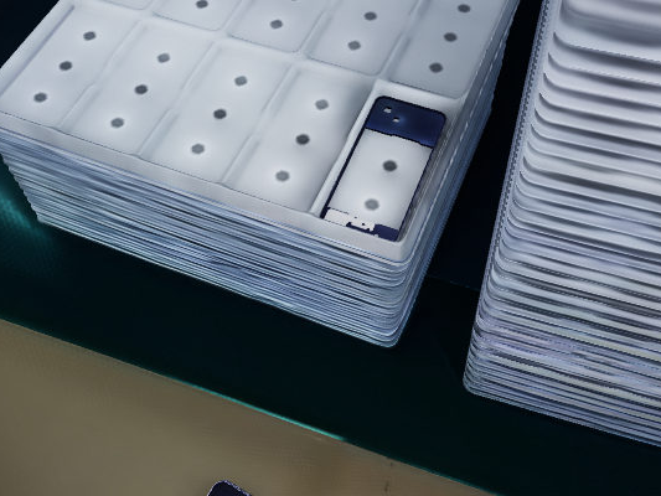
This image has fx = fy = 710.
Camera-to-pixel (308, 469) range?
28.1 inches
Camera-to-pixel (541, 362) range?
26.1 inches
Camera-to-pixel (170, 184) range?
26.5 inches
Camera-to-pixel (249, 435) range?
28.8 inches
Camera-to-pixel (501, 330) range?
25.3 inches
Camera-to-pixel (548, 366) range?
26.3 inches
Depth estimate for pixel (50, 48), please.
30.0 inches
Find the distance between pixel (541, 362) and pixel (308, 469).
10.0 inches
